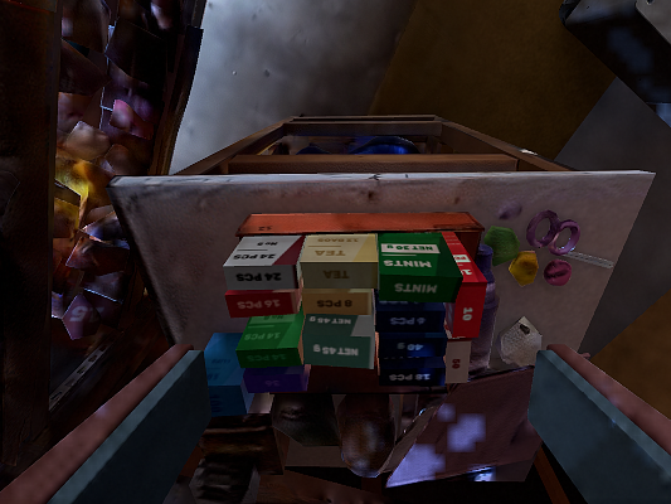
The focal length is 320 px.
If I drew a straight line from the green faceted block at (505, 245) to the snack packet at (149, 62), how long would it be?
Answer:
Just about 640 mm.
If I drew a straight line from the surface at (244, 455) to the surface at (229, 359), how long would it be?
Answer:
Just about 148 mm.
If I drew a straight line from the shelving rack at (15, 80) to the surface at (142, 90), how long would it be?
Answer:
Just about 345 mm.
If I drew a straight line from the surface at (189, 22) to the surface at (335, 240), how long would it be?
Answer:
Just about 583 mm.
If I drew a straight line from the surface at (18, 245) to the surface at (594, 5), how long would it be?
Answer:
Just about 992 mm.
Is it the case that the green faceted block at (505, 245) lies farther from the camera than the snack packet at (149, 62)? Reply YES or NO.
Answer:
NO
